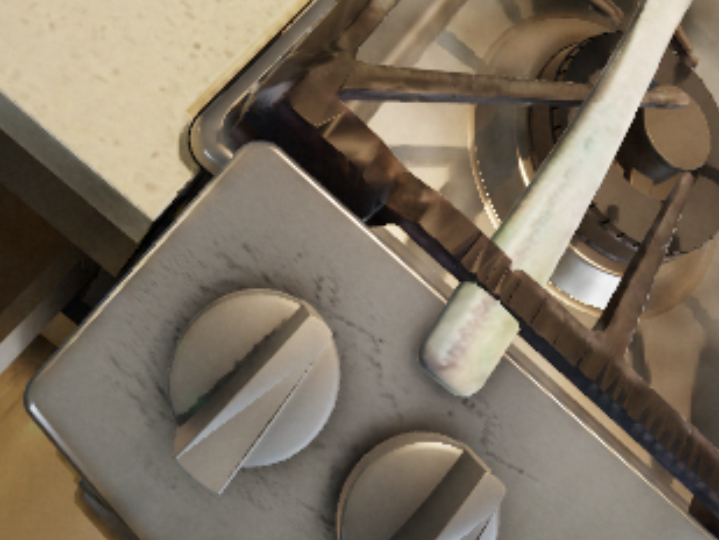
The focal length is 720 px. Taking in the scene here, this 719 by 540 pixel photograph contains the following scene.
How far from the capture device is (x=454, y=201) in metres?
0.32

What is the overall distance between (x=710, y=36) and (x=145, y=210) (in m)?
0.36

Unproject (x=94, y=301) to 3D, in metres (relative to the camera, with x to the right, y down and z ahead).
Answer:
(-0.247, 0.025, 0.673)

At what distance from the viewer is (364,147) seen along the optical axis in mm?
225

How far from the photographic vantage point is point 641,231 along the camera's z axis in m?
0.32

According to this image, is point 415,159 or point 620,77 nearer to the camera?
point 620,77

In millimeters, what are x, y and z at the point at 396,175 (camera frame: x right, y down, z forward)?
(12, -32, 231)

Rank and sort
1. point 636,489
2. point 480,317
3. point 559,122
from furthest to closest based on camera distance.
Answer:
point 559,122 → point 636,489 → point 480,317

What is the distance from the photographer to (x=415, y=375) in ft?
0.79

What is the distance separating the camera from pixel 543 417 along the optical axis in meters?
0.25

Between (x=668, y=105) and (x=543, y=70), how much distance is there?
69 mm

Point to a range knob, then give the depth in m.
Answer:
[222,401], 0.199 m

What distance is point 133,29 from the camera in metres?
0.24

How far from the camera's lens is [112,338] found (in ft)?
0.72

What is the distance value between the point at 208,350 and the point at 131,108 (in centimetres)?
9.0

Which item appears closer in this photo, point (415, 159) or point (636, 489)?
point (636, 489)

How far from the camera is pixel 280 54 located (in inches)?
9.87

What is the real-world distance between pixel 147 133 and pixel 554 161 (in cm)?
14.2
